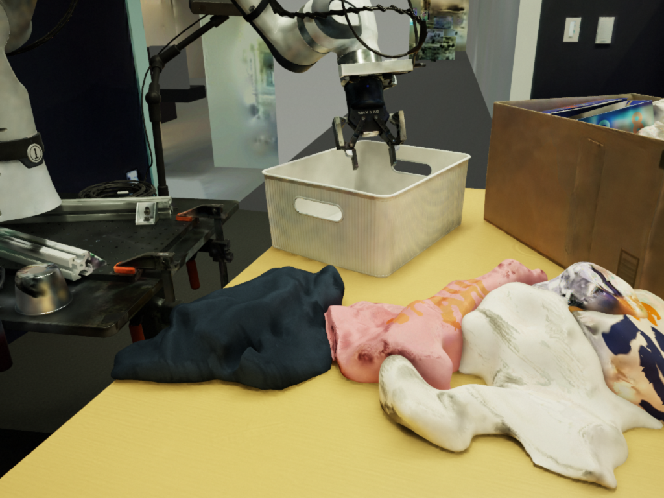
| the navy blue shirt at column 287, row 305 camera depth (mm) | 758 |
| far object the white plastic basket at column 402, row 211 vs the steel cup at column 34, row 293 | white plastic basket |
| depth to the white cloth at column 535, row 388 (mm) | 625 |
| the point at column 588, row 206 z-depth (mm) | 919 |
